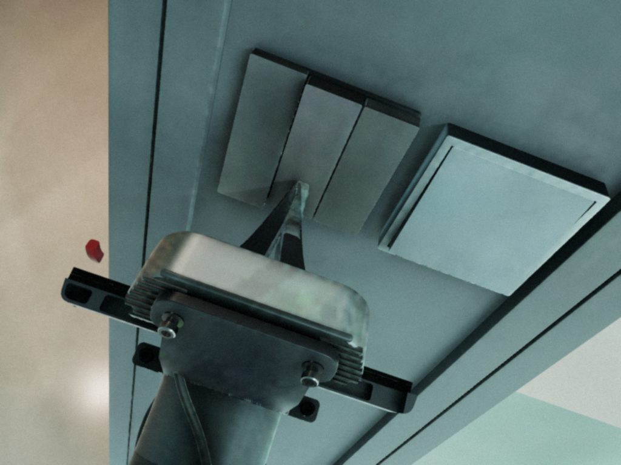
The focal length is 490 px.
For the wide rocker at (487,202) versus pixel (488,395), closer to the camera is the wide rocker at (487,202).
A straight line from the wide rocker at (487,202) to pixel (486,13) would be nine centimetres long.
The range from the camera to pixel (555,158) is twenty-four centimetres.
